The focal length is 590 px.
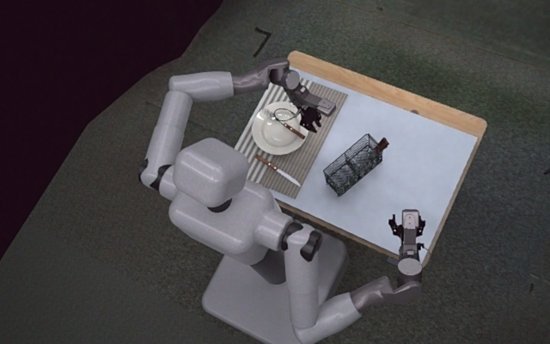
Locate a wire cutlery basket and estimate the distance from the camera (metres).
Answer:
(349, 162), 2.057 metres

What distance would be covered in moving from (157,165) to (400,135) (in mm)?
932

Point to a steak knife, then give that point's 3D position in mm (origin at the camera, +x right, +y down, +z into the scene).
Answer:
(257,156), at (-66, -59, 2192)

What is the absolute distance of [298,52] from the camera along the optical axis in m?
2.350

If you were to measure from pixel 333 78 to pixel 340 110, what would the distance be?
0.496 feet

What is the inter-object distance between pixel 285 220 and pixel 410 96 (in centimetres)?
91.9

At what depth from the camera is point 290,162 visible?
217.4 cm

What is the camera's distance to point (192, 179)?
137.3 cm

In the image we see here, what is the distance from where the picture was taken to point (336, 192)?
2.070 meters

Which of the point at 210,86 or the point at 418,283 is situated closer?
the point at 418,283

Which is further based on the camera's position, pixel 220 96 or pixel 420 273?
pixel 220 96

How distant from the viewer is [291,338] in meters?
2.365

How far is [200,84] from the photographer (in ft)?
5.871

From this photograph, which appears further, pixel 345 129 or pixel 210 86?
pixel 345 129

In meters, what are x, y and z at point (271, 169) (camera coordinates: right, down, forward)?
(-0.014, -0.008, 2.176)

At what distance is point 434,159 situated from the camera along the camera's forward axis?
2.092m

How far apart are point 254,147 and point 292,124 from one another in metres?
0.168

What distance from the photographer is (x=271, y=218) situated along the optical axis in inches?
60.73

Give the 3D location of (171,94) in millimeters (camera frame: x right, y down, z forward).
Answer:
(-312, -234, 1771)
